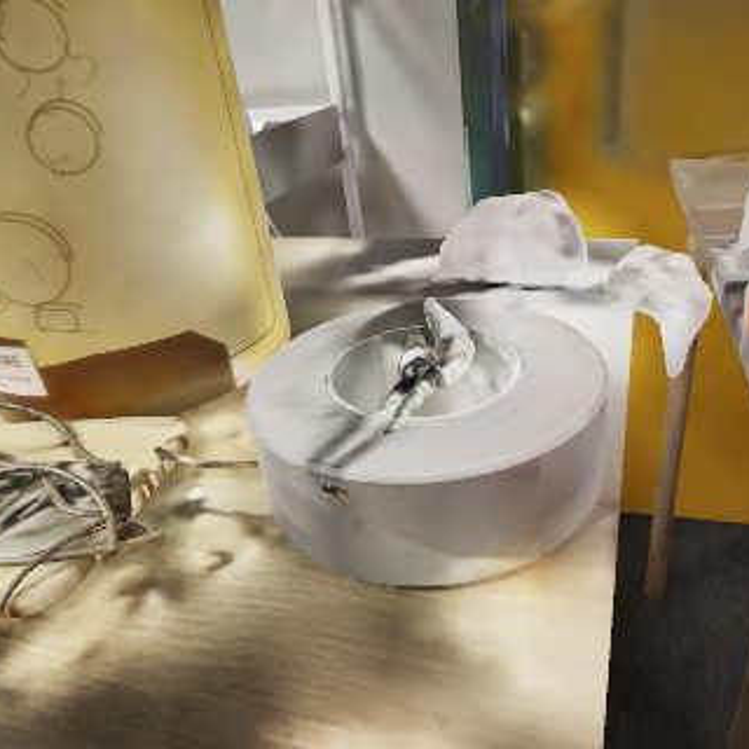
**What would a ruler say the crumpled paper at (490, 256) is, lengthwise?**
9.9cm

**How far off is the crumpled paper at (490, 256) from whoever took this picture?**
43.3cm

